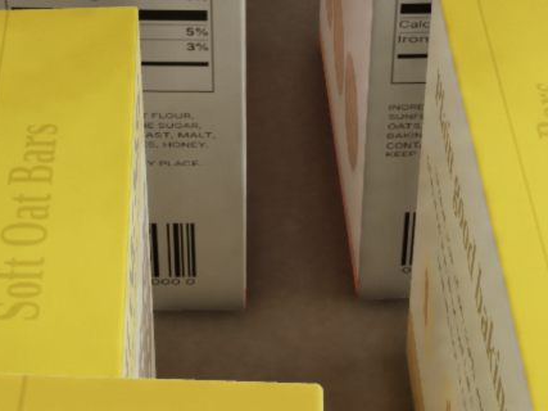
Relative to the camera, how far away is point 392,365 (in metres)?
0.49

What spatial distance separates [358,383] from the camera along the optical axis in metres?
0.49

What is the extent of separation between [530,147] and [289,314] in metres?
0.16

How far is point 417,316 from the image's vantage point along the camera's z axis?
0.46 metres

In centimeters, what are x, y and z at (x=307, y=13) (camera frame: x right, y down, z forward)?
(1.2, -7.1, 63.1)

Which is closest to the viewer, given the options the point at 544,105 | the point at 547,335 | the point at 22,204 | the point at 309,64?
the point at 547,335

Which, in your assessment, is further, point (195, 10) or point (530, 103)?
point (195, 10)

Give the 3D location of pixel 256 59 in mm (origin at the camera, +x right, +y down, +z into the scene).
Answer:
(-6, -52, 608)

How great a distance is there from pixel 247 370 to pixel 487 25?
141 millimetres

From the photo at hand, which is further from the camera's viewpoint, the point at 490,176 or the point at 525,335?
the point at 490,176

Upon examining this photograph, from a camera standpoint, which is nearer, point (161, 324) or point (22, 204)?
point (22, 204)

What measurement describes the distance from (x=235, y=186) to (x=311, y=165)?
8.8 cm

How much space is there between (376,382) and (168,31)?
119mm

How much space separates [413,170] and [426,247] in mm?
48

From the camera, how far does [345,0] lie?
0.51 metres

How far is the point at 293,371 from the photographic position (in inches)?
19.29

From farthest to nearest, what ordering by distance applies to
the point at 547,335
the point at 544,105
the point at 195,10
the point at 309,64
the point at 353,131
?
1. the point at 309,64
2. the point at 353,131
3. the point at 195,10
4. the point at 544,105
5. the point at 547,335

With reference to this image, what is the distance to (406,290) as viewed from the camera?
51.1cm

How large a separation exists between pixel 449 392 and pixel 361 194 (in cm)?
10.3

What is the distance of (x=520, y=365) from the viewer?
312 mm

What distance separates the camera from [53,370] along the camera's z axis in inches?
12.34

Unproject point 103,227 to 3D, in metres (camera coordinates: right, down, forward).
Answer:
(-0.034, 0.005, 0.345)

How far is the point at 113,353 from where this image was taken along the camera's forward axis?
317mm
